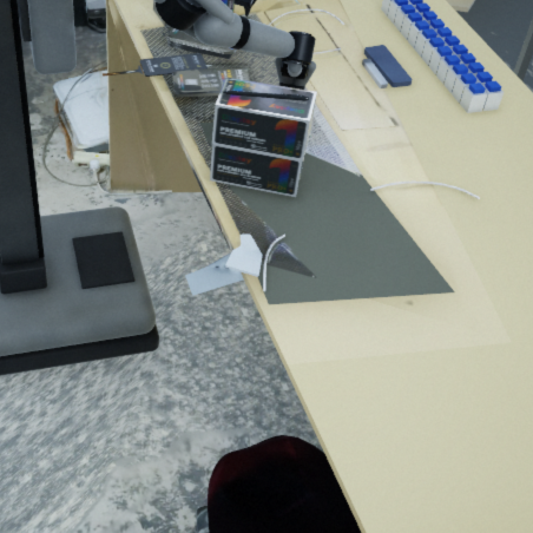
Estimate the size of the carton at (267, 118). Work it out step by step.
Real size ~ 19.4 cm
Endpoints: (214, 110), (311, 126)
Apparent size = sqrt((311 - 214)**2 + (126 - 110)**2) = 98 px
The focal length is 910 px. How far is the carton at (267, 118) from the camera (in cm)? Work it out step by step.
Distance from the camera = focal length * real size / apparent size = 910 * 19.4 / 98 = 180.1 cm
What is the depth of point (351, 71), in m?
2.265
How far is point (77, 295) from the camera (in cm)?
249.7
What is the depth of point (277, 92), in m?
1.840
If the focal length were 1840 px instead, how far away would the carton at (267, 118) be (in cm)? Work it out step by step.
Distance from the camera = focal length * real size / apparent size = 1840 * 19.4 / 98 = 364.2 cm
